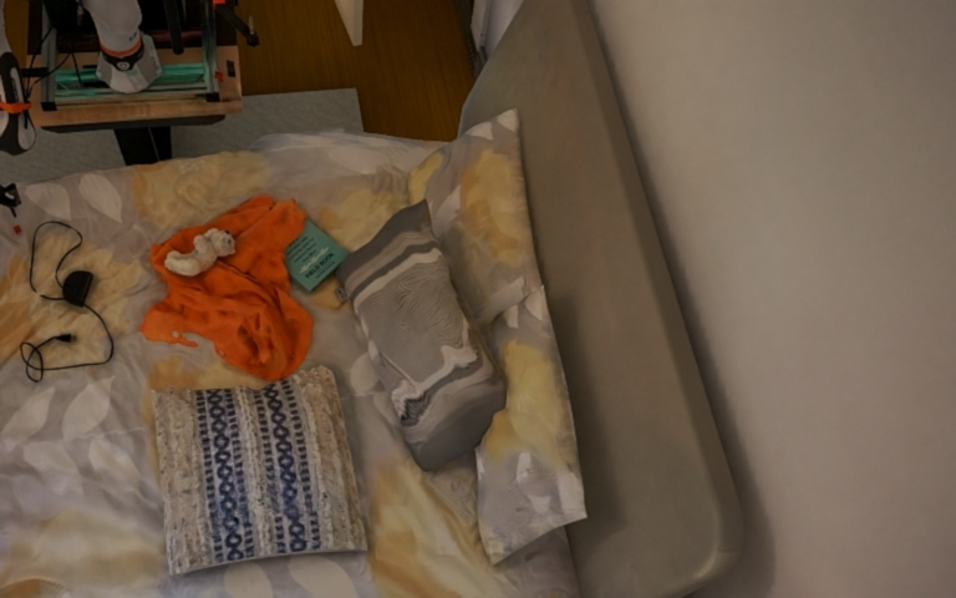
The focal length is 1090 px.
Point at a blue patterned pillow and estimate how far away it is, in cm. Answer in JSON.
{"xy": [243, 446], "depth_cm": 268.8}
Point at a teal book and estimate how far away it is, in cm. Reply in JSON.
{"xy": [313, 251], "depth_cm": 308.6}
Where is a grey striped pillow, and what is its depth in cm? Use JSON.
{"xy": [425, 333], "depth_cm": 278.9}
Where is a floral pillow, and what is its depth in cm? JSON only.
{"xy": [542, 501], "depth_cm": 257.3}
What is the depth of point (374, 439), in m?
2.845
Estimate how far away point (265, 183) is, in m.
3.172
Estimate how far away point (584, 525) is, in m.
2.693
